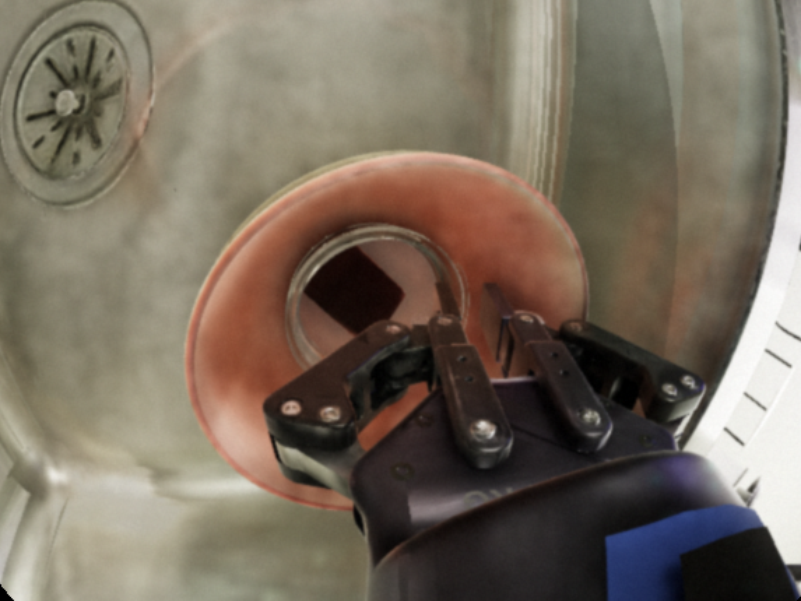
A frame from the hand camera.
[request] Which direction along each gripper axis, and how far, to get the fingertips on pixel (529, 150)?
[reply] Right 4.1 cm / up 7.2 cm / forward 4.1 cm.
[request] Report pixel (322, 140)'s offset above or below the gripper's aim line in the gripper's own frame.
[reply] Up 7.6 cm.
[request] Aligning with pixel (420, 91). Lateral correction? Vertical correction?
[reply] Left 2.0 cm / up 10.1 cm.
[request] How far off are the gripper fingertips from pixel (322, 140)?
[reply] Approx. 10.4 cm.
